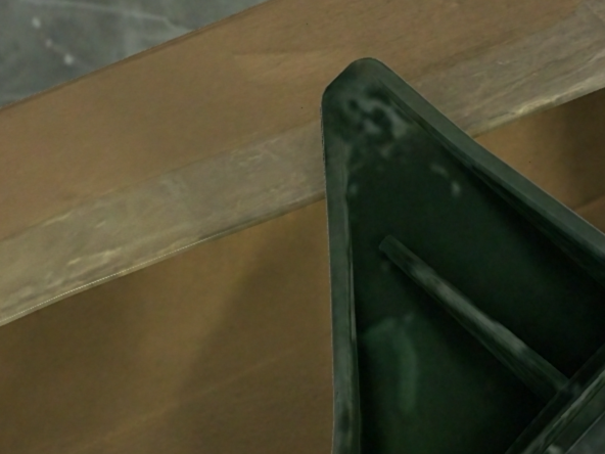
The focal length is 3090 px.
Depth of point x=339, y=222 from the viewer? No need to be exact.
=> Looking through the camera, point x=339, y=222 is about 53 cm away.
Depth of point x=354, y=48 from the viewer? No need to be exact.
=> Looking through the camera, point x=354, y=48 is about 60 cm away.
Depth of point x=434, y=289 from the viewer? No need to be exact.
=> Looking through the camera, point x=434, y=289 is about 52 cm away.
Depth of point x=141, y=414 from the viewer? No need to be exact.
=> Looking through the camera, point x=141, y=414 is about 69 cm away.
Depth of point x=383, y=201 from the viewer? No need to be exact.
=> Looking through the camera, point x=383, y=201 is about 54 cm away.
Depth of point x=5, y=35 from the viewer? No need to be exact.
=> Looking through the camera, point x=5, y=35 is about 83 cm away.
